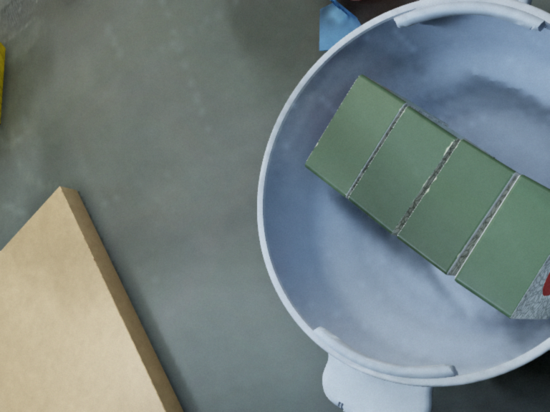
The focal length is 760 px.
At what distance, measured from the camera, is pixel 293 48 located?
34.3 centimetres

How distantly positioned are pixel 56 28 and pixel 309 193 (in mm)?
228

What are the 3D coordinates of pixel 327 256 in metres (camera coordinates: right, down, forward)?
(0.020, 0.019, 0.287)

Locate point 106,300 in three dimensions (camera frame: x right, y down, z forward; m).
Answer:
(-0.081, 0.045, 0.363)

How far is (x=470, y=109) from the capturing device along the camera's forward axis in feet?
0.935

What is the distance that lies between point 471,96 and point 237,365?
0.495ft

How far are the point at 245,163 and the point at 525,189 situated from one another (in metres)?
0.155

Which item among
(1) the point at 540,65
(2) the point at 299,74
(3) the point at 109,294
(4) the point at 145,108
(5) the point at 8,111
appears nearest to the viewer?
(1) the point at 540,65

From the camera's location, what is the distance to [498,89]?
27.5cm

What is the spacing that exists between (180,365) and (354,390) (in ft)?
0.432

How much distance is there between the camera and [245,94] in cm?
35.4

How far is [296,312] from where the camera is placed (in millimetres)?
252

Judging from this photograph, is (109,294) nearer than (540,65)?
No

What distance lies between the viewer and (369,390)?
234mm

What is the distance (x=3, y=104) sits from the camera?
0.455 metres

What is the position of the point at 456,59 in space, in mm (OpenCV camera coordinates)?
(66, -53, 273)

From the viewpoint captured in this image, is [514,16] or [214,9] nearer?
[514,16]

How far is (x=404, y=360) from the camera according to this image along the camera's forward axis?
254 mm

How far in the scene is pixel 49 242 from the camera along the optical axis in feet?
1.285

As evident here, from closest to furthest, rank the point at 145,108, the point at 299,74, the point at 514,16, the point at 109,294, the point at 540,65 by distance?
the point at 514,16 → the point at 540,65 → the point at 299,74 → the point at 109,294 → the point at 145,108

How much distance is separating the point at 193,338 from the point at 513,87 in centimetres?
17.8

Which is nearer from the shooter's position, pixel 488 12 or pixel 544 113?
pixel 488 12
